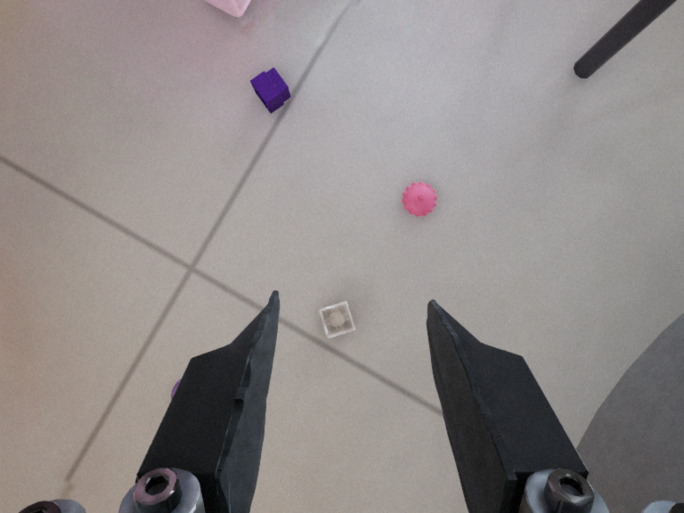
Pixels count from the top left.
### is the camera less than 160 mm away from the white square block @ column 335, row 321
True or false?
False.

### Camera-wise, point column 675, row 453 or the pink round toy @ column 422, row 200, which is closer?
Point column 675, row 453.

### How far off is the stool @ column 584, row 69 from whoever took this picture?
331 mm.

